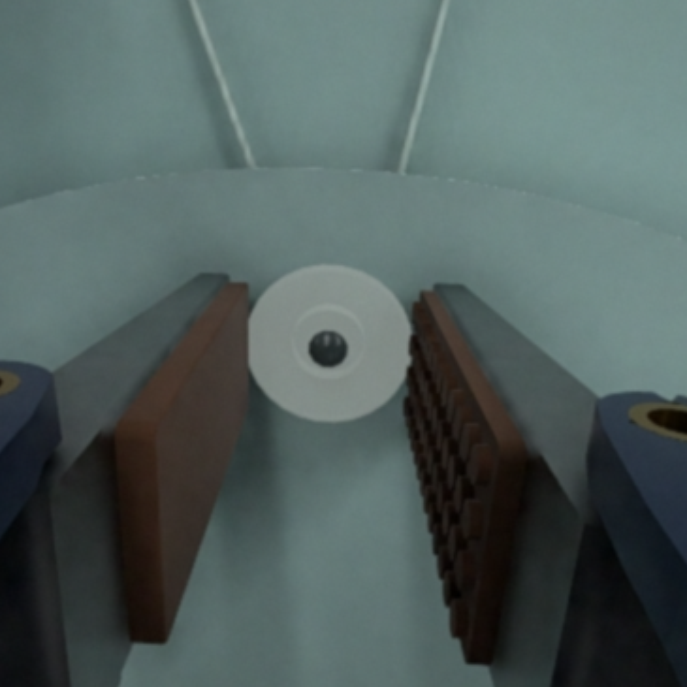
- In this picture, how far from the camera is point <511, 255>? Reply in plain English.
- Its depth is about 10.0 centimeters.
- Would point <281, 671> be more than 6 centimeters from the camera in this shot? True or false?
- true
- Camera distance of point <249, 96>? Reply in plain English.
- About 13.1 centimeters.
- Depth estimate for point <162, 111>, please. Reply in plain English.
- Its depth is about 13.1 centimeters.
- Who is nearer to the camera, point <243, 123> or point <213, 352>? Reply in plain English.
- Point <213, 352> is nearer the lens.
